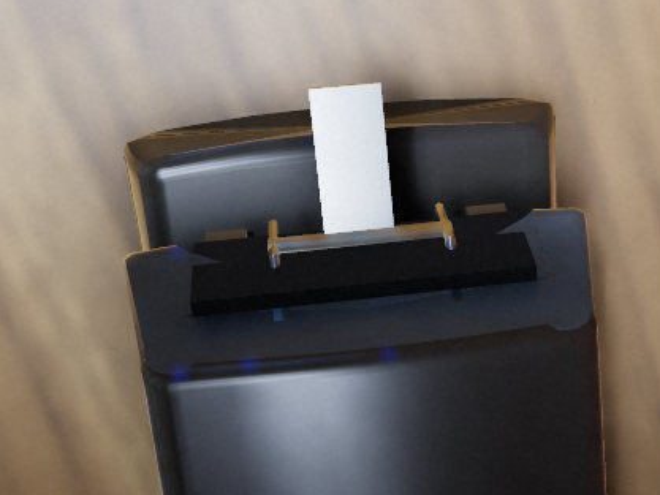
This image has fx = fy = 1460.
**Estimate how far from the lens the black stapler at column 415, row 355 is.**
4.0 inches from the camera.

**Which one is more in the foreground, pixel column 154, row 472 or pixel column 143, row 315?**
The nearer one is pixel column 143, row 315.

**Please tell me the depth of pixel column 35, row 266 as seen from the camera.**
Estimated at 5.5 inches.

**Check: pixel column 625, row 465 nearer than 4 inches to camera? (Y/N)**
N.

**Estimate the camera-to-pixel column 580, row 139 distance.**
Looks like 5.4 inches.

